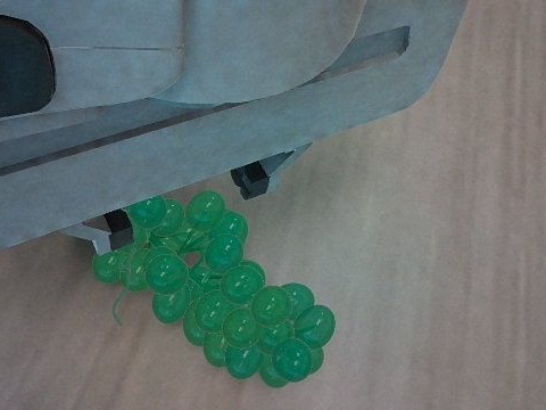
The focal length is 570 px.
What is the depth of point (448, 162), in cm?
37.7
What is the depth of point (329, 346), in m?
0.30
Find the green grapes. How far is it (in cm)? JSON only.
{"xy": [241, 321], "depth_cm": 22.5}
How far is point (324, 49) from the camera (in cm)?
12.9
